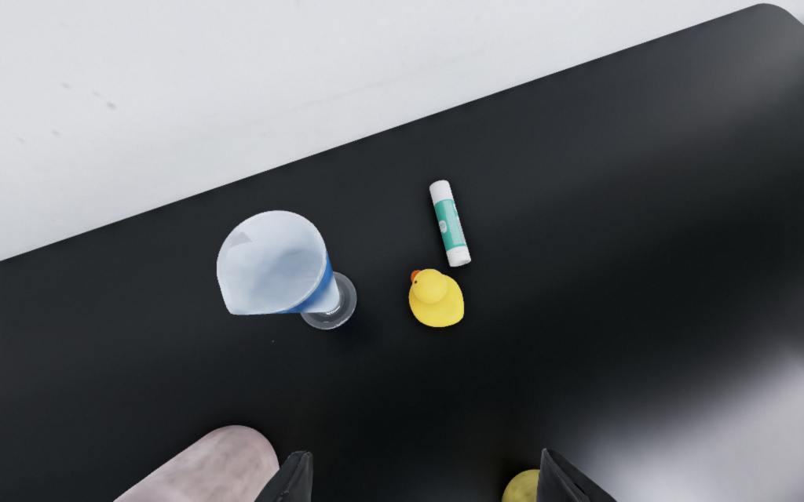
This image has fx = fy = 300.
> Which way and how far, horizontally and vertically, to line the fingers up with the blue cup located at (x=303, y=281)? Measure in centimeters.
left by 8.5 centimetres; up by 3.3 centimetres
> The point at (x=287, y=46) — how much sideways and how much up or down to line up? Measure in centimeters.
left by 8.9 centimetres; up by 20.2 centimetres
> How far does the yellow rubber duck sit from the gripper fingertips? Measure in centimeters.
13.8 centimetres
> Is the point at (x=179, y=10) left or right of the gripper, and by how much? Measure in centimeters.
left by 13.4 centimetres
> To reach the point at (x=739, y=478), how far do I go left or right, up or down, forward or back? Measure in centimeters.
right by 24.7 centimetres; down by 11.5 centimetres; forward by 12.1 centimetres
